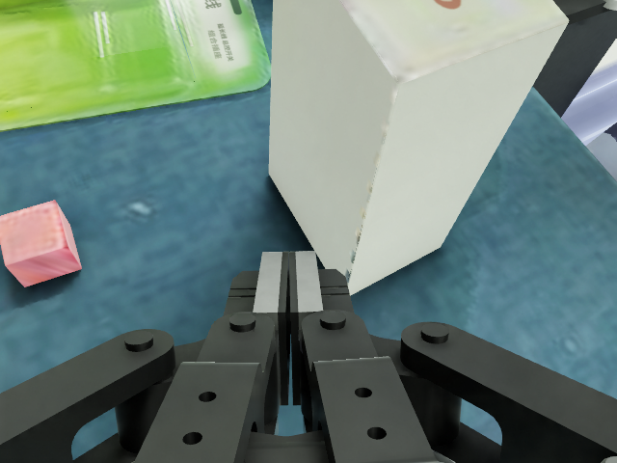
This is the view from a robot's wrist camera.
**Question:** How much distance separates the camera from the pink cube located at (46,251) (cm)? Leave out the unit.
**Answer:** 36.7

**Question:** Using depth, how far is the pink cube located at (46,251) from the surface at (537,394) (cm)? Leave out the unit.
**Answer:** 33.3

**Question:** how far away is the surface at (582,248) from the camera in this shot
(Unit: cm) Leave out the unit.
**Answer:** 43.2

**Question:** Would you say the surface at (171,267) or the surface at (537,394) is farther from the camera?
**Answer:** surface at (171,267)

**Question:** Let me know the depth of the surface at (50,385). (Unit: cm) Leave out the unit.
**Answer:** 9.9

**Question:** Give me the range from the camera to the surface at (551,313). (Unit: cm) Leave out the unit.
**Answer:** 40.8

